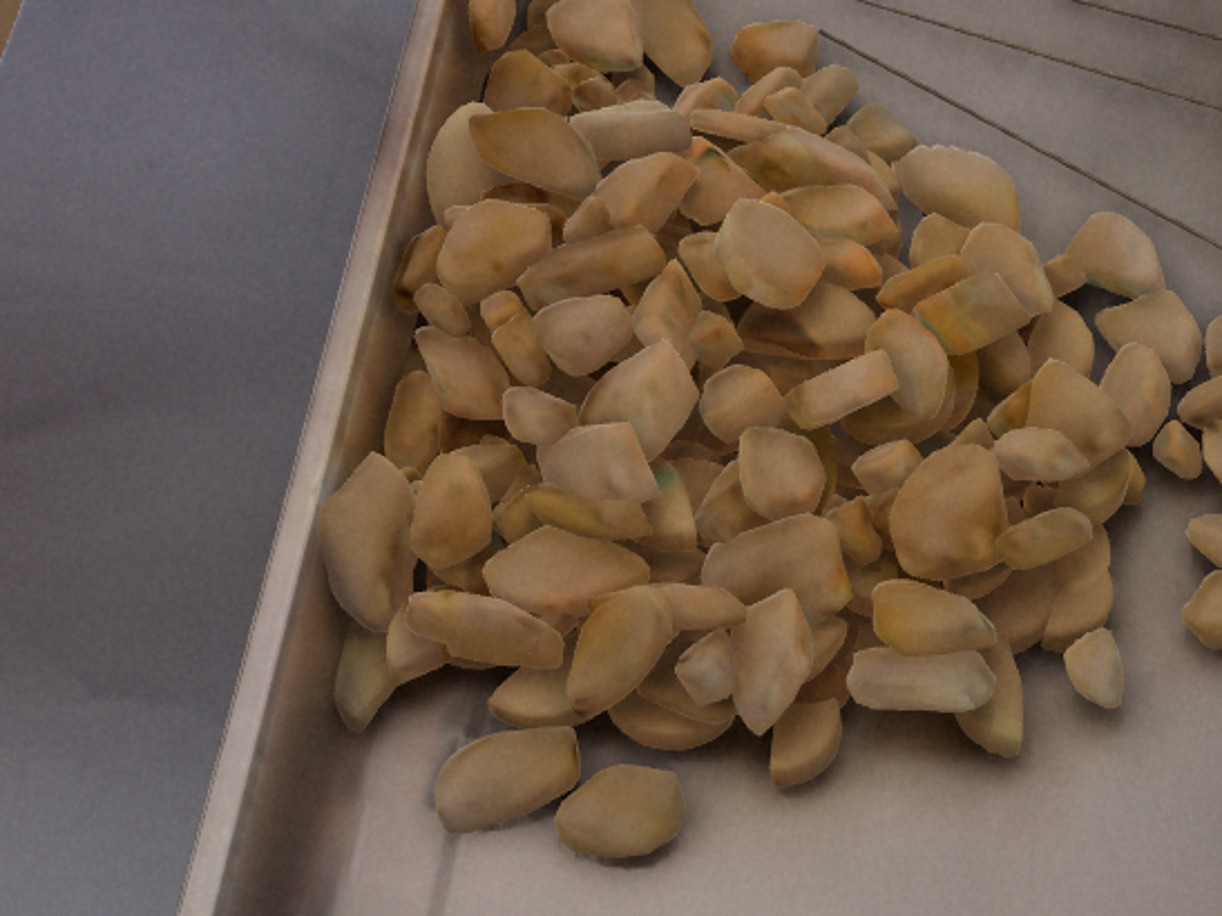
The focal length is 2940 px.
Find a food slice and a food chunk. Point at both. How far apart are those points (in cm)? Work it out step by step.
Food slice: pixel (555, 146), depth ≈ 87.9 cm
Food chunk: pixel (376, 526), depth ≈ 82.6 cm
Gap in the image plane ≈ 12.4 cm
Depth gap = 87.9 - 82.6 = 5.3 cm
Total distance = sqrt(gap in the image plane^2 + depth gap^2) = sqrt(12.4^2 + 5.3^2) = 13.5 cm
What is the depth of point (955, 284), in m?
0.856
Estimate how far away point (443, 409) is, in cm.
86.3
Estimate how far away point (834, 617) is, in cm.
81.9
